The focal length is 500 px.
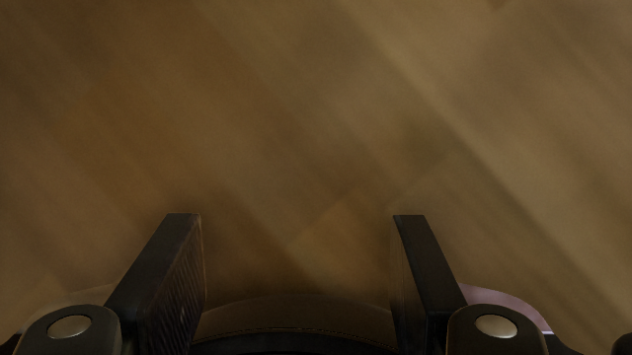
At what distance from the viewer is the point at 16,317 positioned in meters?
0.142

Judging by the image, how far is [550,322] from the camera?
5.10 inches

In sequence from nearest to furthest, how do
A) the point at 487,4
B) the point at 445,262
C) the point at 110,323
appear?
1. the point at 110,323
2. the point at 445,262
3. the point at 487,4

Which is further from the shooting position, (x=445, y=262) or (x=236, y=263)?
(x=236, y=263)

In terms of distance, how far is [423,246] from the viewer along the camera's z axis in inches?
3.61

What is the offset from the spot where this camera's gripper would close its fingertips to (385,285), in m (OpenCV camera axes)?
(0.023, 0.011, 0.020)

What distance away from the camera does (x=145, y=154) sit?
0.446 feet

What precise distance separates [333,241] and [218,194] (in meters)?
0.033

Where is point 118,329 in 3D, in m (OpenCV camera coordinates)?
(-0.026, 0.020, 0.066)

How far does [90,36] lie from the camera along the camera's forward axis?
0.444 ft

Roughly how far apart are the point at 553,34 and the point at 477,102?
25 mm

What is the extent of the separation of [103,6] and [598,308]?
152 millimetres

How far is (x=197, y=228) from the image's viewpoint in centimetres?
10.6

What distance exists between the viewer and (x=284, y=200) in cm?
13.3

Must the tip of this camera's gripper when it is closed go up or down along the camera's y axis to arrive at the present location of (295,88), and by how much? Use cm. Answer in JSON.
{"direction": "up", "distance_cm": 4.1}

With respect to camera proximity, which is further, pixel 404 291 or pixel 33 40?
pixel 33 40

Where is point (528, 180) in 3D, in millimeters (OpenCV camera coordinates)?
(54, 1, 128)

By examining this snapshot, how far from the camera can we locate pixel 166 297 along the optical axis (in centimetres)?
8.3

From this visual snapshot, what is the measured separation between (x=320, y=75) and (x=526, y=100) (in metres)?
0.053

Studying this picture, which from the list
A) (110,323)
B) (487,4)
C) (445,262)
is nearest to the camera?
(110,323)

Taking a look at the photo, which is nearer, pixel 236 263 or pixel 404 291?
pixel 404 291

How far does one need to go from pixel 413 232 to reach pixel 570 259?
0.185ft

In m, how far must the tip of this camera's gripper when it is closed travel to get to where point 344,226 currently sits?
0.024

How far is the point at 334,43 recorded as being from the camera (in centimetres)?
13.0

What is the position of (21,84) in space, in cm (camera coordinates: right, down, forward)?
(-8.1, -2.6, 13.8)

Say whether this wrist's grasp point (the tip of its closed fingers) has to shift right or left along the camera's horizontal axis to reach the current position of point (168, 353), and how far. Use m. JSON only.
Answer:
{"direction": "left", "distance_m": 0.020}

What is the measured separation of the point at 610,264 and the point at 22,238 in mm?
157
